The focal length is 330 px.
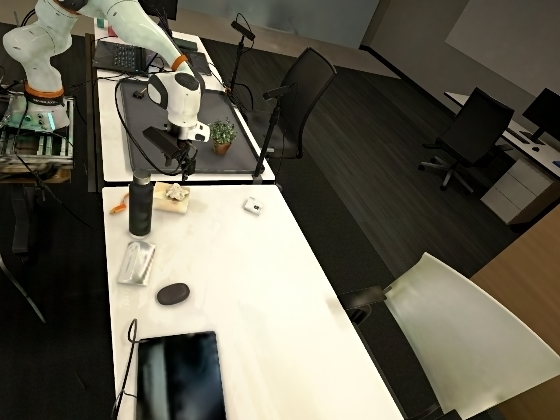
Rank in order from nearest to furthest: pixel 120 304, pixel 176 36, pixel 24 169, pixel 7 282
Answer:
pixel 120 304 → pixel 24 169 → pixel 7 282 → pixel 176 36

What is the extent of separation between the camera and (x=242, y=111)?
2.021m

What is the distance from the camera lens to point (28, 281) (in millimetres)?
1603

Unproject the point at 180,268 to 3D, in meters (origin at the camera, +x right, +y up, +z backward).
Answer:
(-0.341, -0.200, -1.114)

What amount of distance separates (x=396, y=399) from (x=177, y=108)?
4.143 ft

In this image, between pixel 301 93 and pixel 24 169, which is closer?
pixel 24 169

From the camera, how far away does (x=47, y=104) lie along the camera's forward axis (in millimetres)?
1302

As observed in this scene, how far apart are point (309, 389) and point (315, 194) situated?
78.99 inches

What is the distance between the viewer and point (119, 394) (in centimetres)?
73.0

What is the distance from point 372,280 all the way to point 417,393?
2.404 feet

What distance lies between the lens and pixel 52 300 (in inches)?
61.93

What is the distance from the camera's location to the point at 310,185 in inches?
115.30

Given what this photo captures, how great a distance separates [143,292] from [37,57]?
910mm

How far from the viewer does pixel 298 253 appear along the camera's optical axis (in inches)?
52.56

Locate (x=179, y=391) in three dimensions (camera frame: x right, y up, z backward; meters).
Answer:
(-0.259, -0.469, -0.845)

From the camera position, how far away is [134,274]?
100.0 cm

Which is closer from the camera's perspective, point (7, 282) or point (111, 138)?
point (111, 138)
